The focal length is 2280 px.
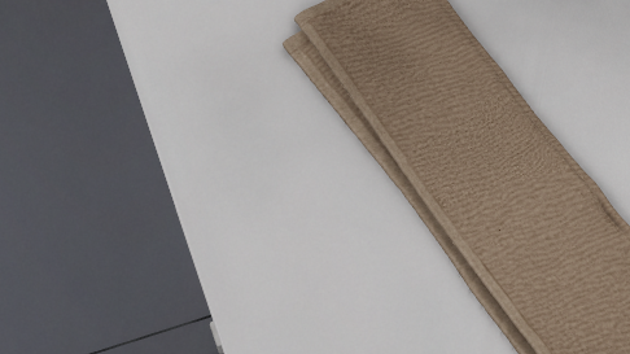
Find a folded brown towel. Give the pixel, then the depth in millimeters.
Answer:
(501, 235), 2296 millimeters

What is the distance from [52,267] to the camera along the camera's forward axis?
131.07 inches

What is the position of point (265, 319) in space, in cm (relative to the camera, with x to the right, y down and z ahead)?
(-5.0, 14.3, 229.0)

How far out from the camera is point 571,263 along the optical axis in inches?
89.33

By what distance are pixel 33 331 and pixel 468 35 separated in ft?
3.481

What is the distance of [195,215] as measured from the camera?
2.376 m

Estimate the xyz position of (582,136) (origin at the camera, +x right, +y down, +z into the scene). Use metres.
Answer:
(0.279, -0.042, 2.371)

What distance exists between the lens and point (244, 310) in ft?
7.544

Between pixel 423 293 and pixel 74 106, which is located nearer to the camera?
pixel 423 293

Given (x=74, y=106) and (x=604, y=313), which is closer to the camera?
(x=604, y=313)

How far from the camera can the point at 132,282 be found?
3.295 m

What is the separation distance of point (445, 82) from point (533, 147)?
0.130m

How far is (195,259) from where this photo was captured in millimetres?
2343

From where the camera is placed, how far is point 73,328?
3263mm

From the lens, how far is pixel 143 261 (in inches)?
130.46

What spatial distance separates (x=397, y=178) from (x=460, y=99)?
0.378 feet

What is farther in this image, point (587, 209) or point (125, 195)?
point (125, 195)

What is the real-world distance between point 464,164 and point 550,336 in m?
0.230
